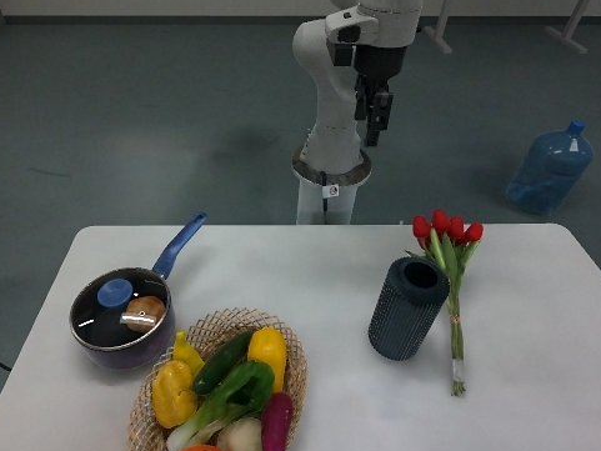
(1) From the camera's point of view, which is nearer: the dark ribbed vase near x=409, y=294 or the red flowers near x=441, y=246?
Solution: The dark ribbed vase, it seems.
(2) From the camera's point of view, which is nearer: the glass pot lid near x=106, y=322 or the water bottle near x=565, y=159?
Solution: The glass pot lid, it seems.
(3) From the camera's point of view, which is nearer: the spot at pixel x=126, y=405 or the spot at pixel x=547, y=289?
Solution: The spot at pixel x=126, y=405, it seems.
